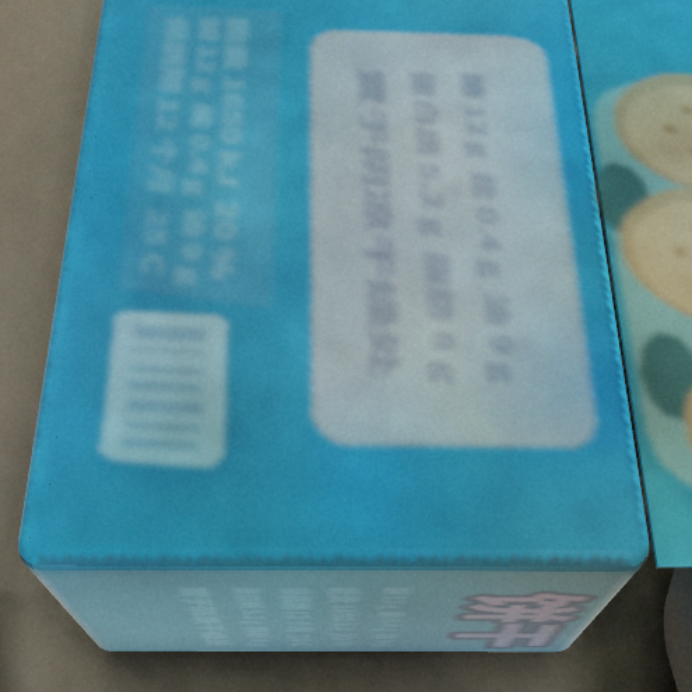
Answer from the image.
What's the distance between the blue food package seen at [318, 56] and the spot at [347, 673]?
Answer: 7.6 centimeters
What distance is the blue food package seen at [318, 56] from the camera at?
Answer: 12.7 centimeters
The spot at [4, 334] vs the spot at [206, 206]: is the first one nearer the camera?
Answer: no
how far behind the spot at [92, 512], depth-wise, is the spot at [589, 646]?
Answer: 3.3 centimeters
In three-dimensional space, how far apart are the spot at [206, 206] and the spot at [92, 512]?
Answer: 3.6 centimeters
Of the two, the spot at [347, 673] and the spot at [125, 569], which one is farther back?
Answer: the spot at [347, 673]
